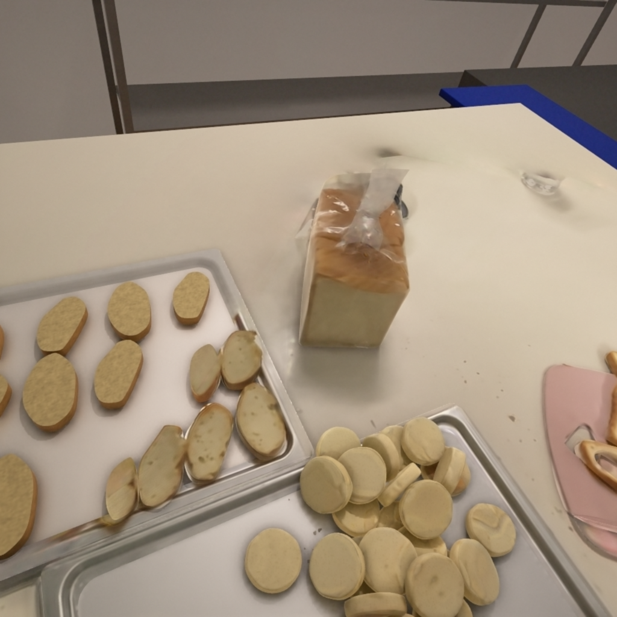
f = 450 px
| greater camera distance (pixel (x=159, y=357), the baguette slice at (x=125, y=485)) | Pixel (x=159, y=357) |
| farther from viewpoint the pink cutting board at (x=594, y=391) vs the bread loaf at (x=363, y=267) | The pink cutting board |
| pixel (x=46, y=480) distance to camera | 0.442 metres |
